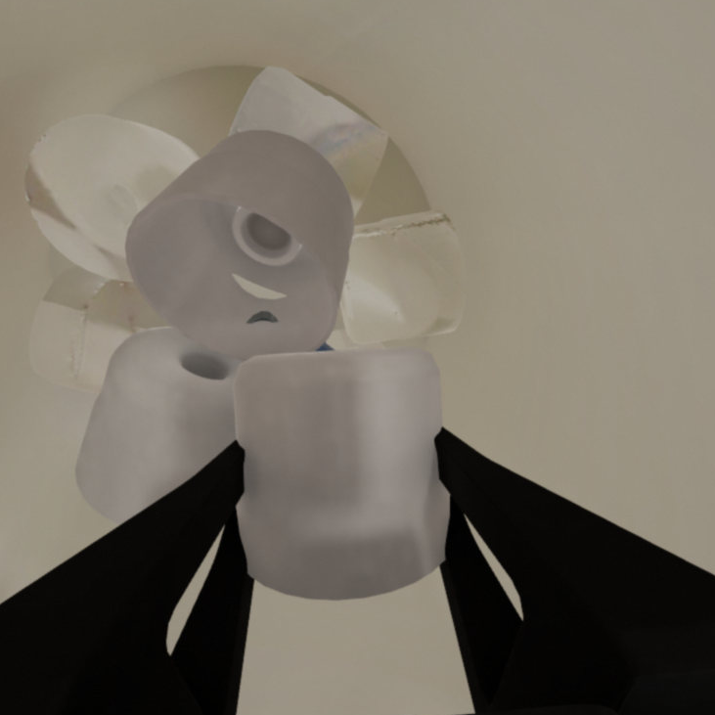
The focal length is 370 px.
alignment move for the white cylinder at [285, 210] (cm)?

Translate 1 cm left and 6 cm up.

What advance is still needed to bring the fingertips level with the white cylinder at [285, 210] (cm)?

It's 1 cm.

